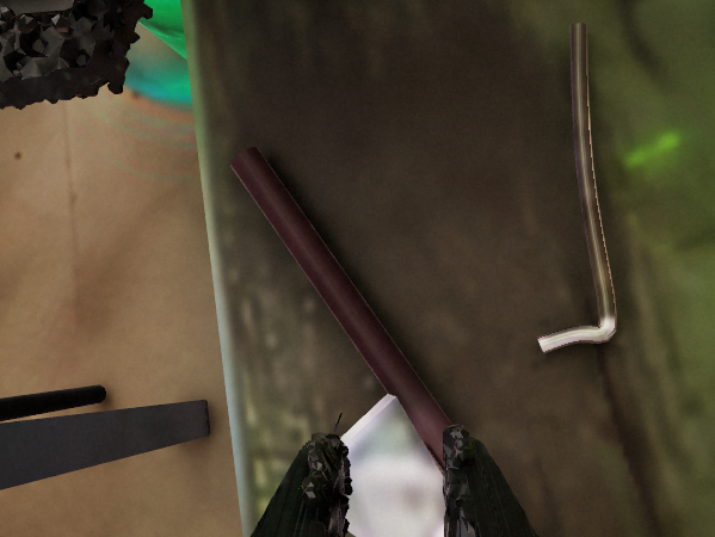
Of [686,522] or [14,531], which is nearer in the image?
[686,522]

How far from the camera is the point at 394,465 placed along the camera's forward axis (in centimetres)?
11.1

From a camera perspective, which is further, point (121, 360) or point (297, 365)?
point (121, 360)

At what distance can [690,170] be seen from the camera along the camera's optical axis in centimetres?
18.3

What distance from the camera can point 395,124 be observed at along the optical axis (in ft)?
0.64

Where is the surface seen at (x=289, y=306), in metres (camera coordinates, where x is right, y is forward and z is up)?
(-0.016, 0.195, -0.009)

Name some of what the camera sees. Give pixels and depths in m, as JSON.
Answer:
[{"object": "dark reddish-brown rod", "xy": [328, 272], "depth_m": 0.186}, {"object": "black rod", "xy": [34, 401], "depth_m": 0.820}, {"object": "thin bent metal rod", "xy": [584, 168], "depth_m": 0.183}]

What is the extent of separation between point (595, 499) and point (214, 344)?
0.83m

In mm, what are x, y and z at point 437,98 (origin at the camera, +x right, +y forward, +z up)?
(19, 195, 41)

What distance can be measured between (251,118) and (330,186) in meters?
0.03

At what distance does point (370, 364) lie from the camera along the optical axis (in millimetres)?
183

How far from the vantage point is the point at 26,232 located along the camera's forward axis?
1.03 m

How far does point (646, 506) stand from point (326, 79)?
122 millimetres

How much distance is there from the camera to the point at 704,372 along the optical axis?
0.18m

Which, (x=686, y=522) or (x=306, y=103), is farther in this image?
(x=306, y=103)

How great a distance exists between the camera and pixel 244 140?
20.2cm

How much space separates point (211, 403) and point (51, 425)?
36.5 cm

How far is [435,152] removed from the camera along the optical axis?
19.4 centimetres
